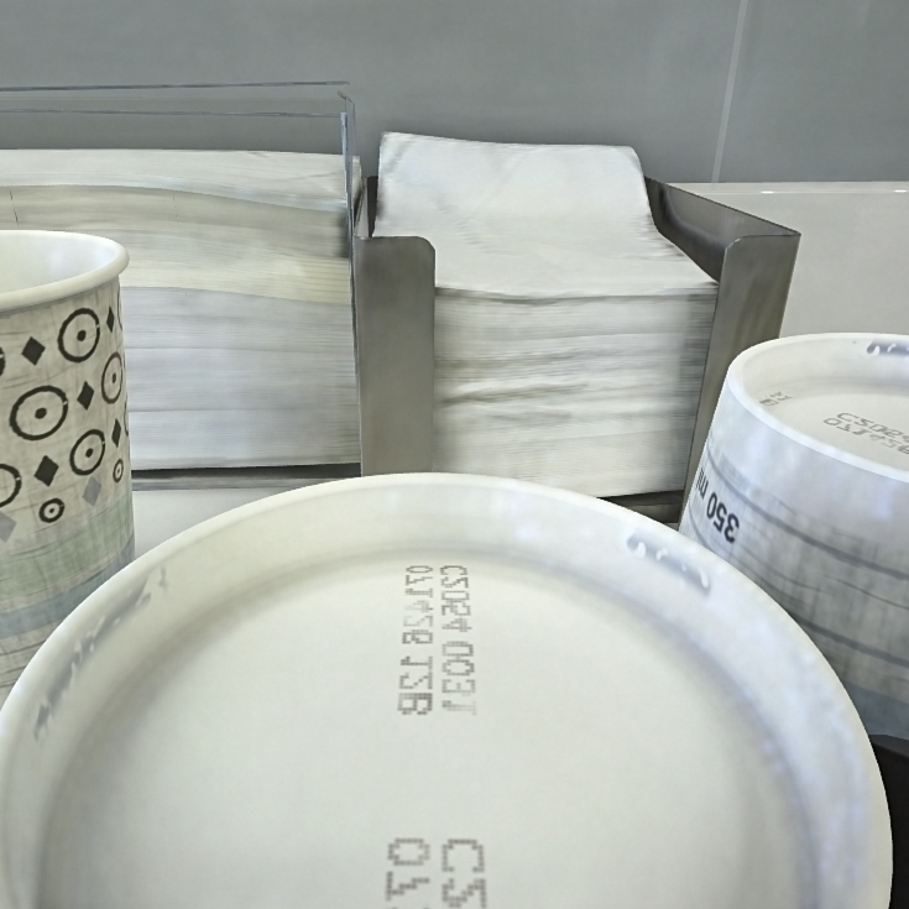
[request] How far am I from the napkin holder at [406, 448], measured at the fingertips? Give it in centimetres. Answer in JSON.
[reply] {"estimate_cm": 18}
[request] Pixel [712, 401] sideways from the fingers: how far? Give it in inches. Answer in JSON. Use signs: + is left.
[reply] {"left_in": -4}
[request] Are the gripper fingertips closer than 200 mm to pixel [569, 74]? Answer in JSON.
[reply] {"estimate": false}
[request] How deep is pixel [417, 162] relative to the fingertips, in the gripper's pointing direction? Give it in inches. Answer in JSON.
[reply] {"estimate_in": 11}
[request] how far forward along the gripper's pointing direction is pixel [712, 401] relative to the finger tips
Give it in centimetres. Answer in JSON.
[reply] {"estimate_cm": 18}
